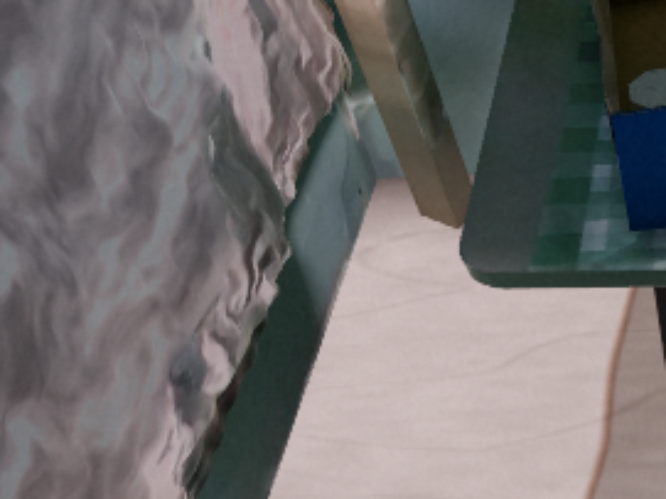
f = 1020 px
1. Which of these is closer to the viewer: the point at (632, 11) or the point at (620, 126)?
the point at (620, 126)
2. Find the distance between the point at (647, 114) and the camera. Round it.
26 in
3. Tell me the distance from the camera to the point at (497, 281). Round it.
30 in
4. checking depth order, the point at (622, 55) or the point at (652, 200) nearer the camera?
the point at (652, 200)
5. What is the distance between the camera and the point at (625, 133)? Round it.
26 in
